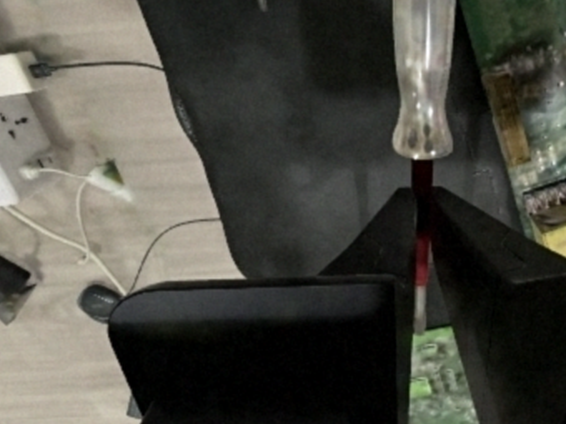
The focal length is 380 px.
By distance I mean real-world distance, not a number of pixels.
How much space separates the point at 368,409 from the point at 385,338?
11 mm

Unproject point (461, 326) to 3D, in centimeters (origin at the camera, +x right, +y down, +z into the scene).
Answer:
(4.0, 2.4, 7.6)

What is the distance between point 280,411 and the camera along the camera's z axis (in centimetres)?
4.4

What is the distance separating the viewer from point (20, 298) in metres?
0.69

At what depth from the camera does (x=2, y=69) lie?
46.1 centimetres

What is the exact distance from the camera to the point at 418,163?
0.296 ft

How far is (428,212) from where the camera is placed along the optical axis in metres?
0.10

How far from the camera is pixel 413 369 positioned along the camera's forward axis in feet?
0.64

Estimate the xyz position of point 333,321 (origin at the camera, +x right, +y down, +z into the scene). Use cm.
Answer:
(0.6, 1.0, 3.9)

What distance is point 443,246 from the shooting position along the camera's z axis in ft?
0.27

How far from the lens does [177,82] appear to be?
14.3 centimetres

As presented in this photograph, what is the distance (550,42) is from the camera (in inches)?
4.06

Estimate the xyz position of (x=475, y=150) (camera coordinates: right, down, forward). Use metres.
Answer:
(0.078, -0.025, 0.133)
